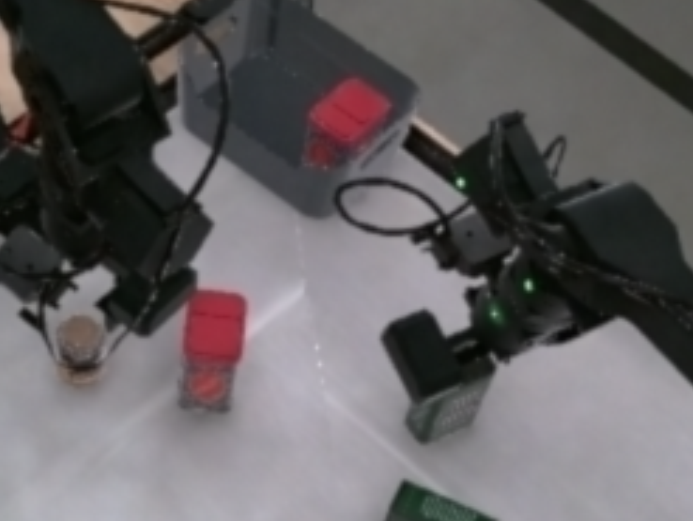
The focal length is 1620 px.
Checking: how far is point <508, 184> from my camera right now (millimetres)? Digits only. 1087
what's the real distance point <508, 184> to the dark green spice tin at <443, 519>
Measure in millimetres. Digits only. 281
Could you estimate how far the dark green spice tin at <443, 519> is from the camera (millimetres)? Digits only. 1218
